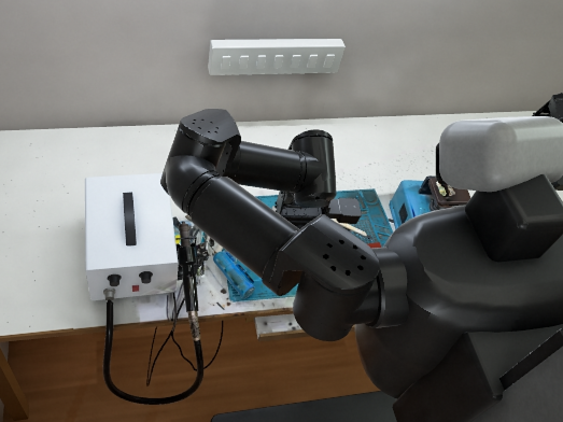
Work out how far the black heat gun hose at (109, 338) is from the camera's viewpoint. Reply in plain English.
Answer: Roughly 1.18 m.
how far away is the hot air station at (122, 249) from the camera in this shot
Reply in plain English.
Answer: It's 1.17 m away.
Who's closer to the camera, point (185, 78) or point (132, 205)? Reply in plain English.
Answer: Point (132, 205), it seems.
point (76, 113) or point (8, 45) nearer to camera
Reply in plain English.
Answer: point (8, 45)
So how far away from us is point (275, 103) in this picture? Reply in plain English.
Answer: Estimated at 1.64 m.
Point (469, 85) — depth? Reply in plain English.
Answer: Close to 1.76 m.
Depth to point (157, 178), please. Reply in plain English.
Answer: About 1.30 m.
